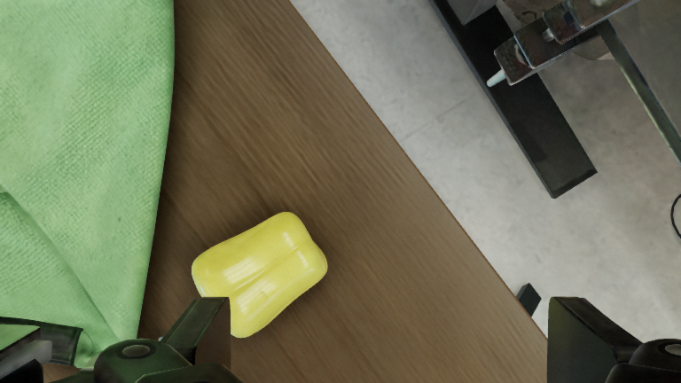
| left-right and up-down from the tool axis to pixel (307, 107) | left: 2.7 cm / up: 5.3 cm |
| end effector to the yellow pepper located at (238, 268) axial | 15.4 cm |
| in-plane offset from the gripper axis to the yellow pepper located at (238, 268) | left: 5.5 cm / down: 1.8 cm |
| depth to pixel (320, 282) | 35.6 cm |
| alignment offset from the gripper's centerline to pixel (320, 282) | left: 2.0 cm / down: 3.3 cm |
